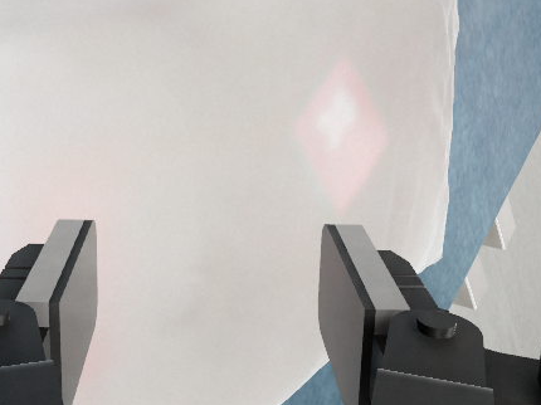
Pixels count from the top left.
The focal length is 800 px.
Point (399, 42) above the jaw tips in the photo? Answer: yes
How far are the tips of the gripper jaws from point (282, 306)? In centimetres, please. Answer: 18.1
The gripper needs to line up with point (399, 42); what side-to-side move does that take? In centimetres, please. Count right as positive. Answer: 9.0
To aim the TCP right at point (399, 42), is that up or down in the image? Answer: up
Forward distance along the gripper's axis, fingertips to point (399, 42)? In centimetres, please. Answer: 23.4
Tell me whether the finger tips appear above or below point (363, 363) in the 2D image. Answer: above
